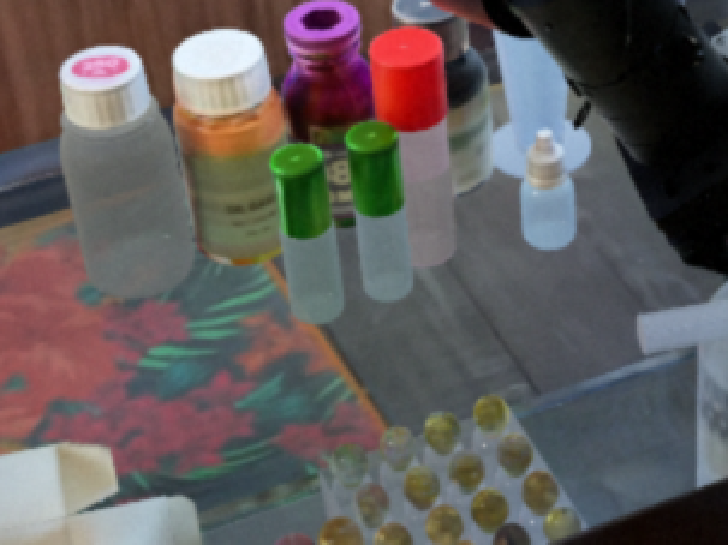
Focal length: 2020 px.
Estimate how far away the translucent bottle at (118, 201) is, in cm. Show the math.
True span: about 5.4 cm
Edges: (72, 210), (182, 189)
Apparent span = sqrt((182 - 72)^2 + (210 - 189)^2) = 112 px
Depth = focal length * true span / apparent span = 2020 * 5.4 / 112 = 97.4 cm
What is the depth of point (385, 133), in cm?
95.7
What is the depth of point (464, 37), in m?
1.030
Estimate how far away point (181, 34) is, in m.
2.586
